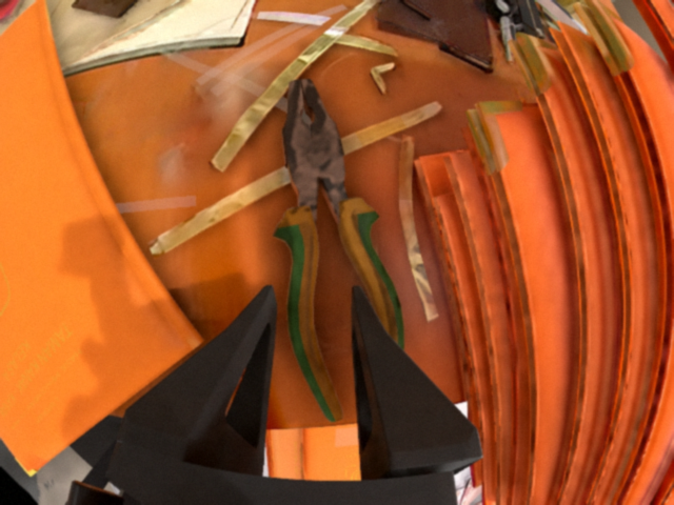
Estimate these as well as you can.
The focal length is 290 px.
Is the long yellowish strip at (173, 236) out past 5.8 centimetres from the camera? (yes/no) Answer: Yes.
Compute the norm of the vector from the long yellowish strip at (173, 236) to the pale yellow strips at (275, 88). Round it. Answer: 9 centimetres.
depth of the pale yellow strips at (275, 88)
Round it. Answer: 14 centimetres.
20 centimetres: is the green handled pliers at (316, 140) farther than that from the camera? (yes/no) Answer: No.
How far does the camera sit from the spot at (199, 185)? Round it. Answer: 14 centimetres.
